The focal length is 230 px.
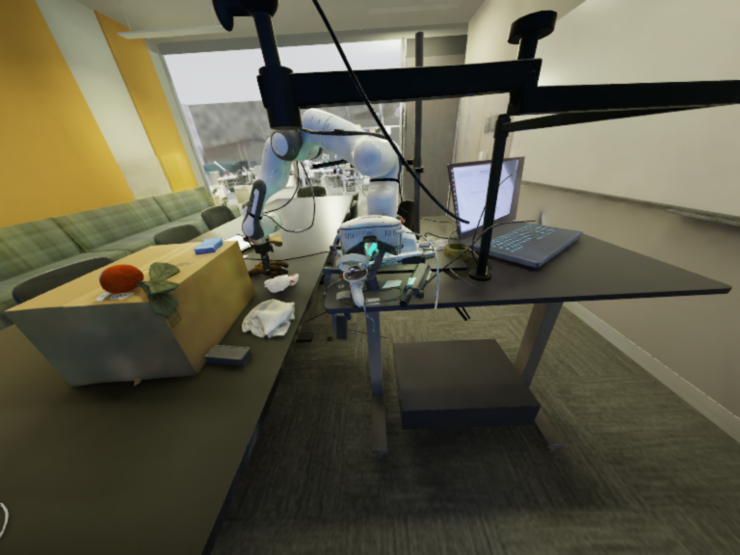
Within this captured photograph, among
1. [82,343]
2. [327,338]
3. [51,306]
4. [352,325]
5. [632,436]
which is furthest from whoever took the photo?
[352,325]

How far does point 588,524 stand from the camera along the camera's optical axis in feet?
2.89

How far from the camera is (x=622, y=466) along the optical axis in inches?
40.58

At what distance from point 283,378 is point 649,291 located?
68.73 inches

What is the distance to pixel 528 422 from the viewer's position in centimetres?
107.3

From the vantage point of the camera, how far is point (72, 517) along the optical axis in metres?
0.42

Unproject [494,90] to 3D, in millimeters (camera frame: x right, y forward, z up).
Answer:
(109, 203, 164)

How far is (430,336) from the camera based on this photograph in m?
1.81

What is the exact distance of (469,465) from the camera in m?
1.06

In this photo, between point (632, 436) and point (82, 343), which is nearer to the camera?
point (82, 343)

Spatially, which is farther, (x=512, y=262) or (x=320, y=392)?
(x=320, y=392)

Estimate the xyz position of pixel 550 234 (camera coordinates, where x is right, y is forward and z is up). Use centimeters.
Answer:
(80.2, 103.0, 19.0)

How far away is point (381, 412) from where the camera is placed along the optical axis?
1176 millimetres

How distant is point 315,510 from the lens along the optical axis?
95.4cm

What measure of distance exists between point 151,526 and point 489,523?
1.10 metres

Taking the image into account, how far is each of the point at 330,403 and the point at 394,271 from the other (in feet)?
3.22

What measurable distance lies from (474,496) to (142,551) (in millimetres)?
1103

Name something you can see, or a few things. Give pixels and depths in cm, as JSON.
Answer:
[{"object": "vr headset", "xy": [362, 227], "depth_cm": 65.4}, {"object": "vr controller", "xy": [352, 277], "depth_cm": 66.4}, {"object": "cardboard box", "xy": [63, 328], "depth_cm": 58.5}, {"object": "grey block", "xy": [215, 353], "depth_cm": 72.2}, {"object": "white crumpled cloth", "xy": [275, 320], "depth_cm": 83.6}, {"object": "radish plush", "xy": [131, 275], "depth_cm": 59.2}]
